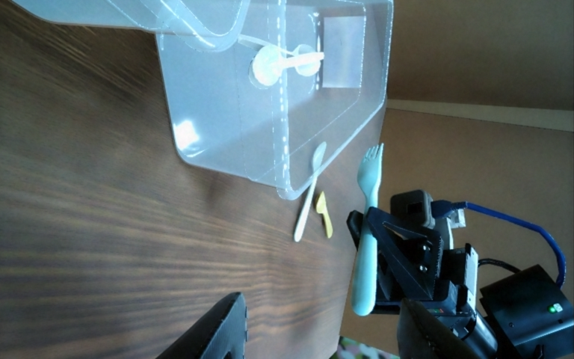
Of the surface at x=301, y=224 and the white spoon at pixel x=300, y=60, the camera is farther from the surface at x=301, y=224.
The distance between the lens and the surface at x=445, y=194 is 0.946 metres.
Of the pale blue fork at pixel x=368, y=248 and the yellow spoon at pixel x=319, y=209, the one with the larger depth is the yellow spoon.
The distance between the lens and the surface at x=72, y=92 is 0.178 metres.
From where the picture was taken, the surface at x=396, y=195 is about 0.372 metres away.
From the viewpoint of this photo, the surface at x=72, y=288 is 0.196 metres away.
